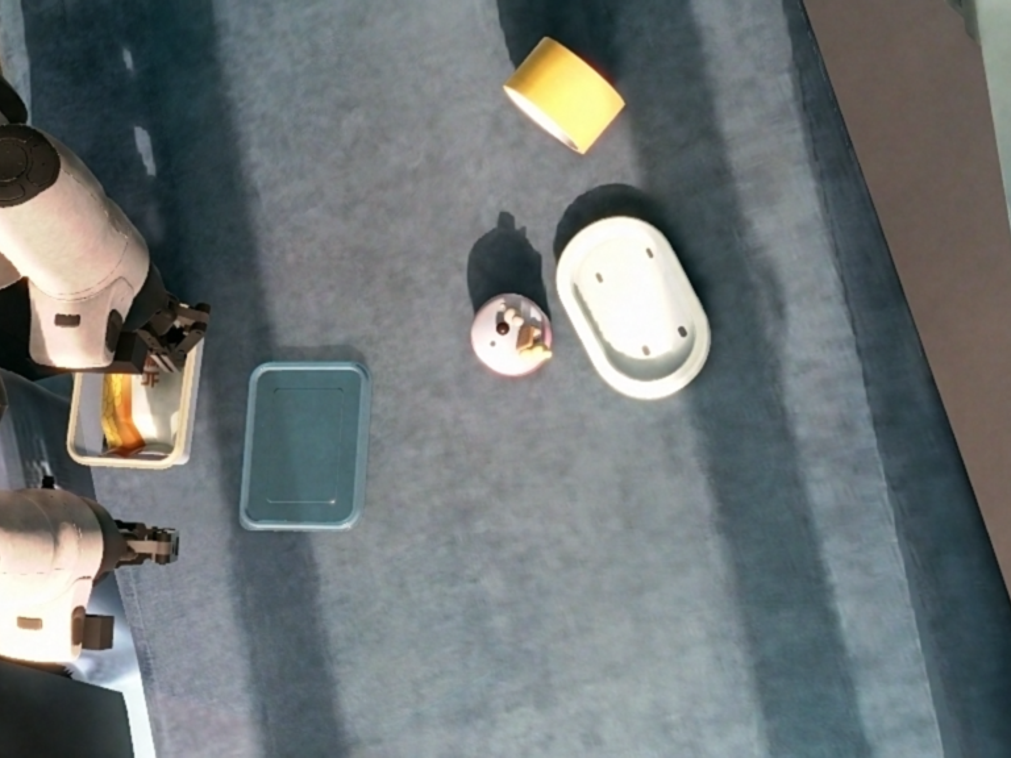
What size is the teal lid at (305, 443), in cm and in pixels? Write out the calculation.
Physical size ~ 14.7 cm
Opposite edges: (300, 530), (311, 362)
Apparent size = sqrt((311 - 300)**2 + (530 - 362)**2) = 168 px
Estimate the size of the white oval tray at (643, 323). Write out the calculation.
Physical size ~ 16.3 cm
Opposite edges: (590, 223), (676, 390)
Apparent size = sqrt((676 - 590)**2 + (390 - 223)**2) = 188 px
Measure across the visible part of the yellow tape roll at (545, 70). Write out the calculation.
Physical size ~ 8.9 cm
Opposite edges: (524, 61), (604, 128)
Apparent size = sqrt((604 - 524)**2 + (128 - 61)**2) = 104 px
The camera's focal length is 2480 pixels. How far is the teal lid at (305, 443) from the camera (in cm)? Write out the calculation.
Depth = focal length * physical size / apparent size = 2480 * 14.7 / 168 = 217.0 cm
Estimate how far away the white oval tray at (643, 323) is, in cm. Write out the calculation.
Depth = focal length * physical size / apparent size = 2480 * 16.3 / 188 = 215.0 cm
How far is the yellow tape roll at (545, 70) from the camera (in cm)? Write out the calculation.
Depth = focal length * physical size / apparent size = 2480 * 8.9 / 104 = 212.2 cm
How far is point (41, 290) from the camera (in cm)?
190.9
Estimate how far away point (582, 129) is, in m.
2.068
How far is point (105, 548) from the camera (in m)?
1.916
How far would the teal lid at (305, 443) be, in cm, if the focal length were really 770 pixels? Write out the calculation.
Depth = focal length * physical size / apparent size = 770 * 14.7 / 168 = 67.4 cm
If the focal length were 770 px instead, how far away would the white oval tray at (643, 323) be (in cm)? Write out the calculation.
Depth = focal length * physical size / apparent size = 770 * 16.3 / 188 = 66.8 cm
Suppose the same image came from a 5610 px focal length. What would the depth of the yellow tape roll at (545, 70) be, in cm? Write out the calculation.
Depth = focal length * physical size / apparent size = 5610 * 8.9 / 104 = 480.1 cm
